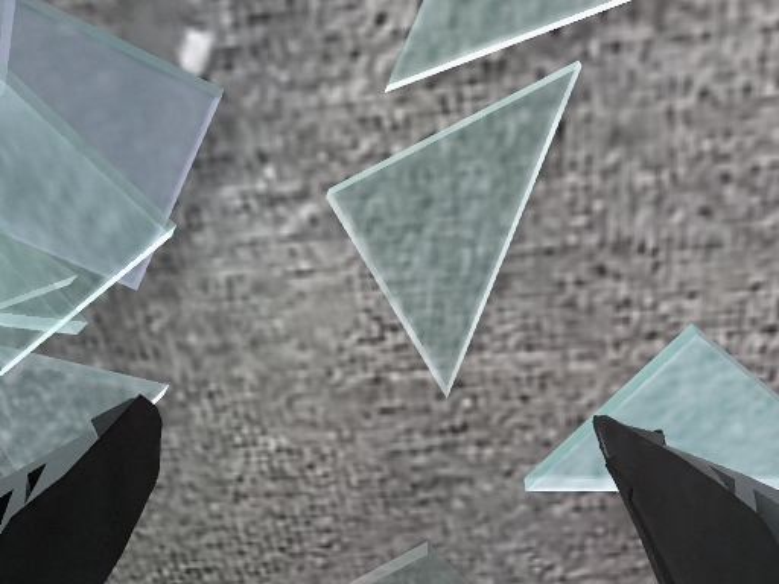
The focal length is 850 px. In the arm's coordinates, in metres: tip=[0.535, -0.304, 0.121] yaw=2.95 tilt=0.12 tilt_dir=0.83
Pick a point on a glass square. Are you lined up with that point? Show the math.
Glass square: at (114, 108)
Spot straight below the gripper: (395, 305)
Error right in the image ≈ -0.054 m
Error up in the image ≈ 0.043 m
Image right, in the arm's axes = (cos(yaw), sin(yaw)) = (cos(2.95), sin(2.95)) = (-0.982, 0.190)
Image up, in the arm's axes = (-sin(yaw), cos(yaw)) = (-0.190, -0.982)
Move = error right * image right + error up * image up = -0.054 * (-0.982, 0.190) + 0.043 * (-0.190, -0.982) = (0.045, -0.052) m
Target = tip + move = (0.535, -0.304) + (0.045, -0.052) = (0.580, -0.356) m
Distance to move = sqrt(0.045^2 + (-0.052)^2) = 0.069 m
Lined up (within 0.02 m)? 0.069 >= 0.02, so no
